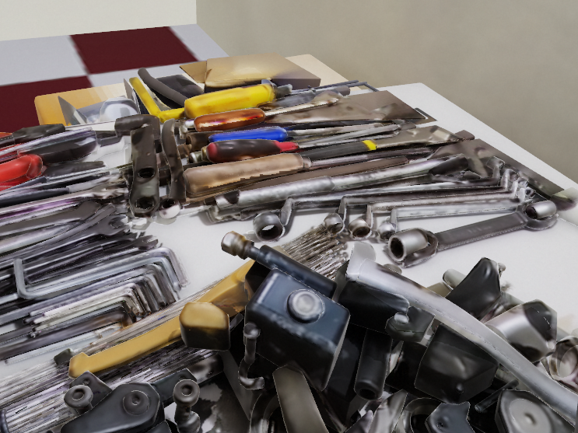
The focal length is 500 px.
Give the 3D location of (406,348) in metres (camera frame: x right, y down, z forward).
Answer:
(0.067, 0.075, 0.295)

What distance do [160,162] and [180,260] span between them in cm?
11.9

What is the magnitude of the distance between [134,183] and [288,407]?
241 millimetres

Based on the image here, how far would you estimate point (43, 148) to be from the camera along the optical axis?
0.421m

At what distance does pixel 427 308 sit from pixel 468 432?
0.061 meters

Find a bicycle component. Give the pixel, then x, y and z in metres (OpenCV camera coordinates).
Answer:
(510,342), at (0.112, 0.064, 0.263)

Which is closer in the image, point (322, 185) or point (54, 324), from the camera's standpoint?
point (54, 324)

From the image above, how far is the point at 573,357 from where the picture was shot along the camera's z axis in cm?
29.4

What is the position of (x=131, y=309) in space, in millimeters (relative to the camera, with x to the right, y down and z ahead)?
(-100, 58, 322)

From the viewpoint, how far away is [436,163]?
1.571ft

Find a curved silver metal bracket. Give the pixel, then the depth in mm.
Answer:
(376, 429), 235 mm

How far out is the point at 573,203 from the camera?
0.438m

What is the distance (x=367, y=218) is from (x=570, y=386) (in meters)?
0.177

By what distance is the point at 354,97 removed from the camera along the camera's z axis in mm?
551

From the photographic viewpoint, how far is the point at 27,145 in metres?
0.412

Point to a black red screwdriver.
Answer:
(229,147)

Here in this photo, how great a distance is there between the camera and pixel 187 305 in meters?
0.269

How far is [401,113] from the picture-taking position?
1.780ft

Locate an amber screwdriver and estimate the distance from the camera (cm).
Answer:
(244,120), 48.8 cm

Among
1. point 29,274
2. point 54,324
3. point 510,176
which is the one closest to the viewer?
point 54,324

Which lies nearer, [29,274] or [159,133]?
[29,274]
